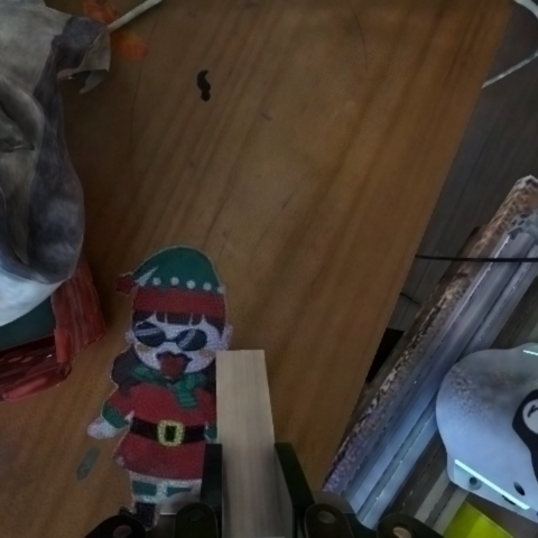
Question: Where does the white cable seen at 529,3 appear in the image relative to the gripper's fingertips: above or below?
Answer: Above

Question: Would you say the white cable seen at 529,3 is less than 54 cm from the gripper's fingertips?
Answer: Yes

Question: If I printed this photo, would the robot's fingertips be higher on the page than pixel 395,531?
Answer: Yes

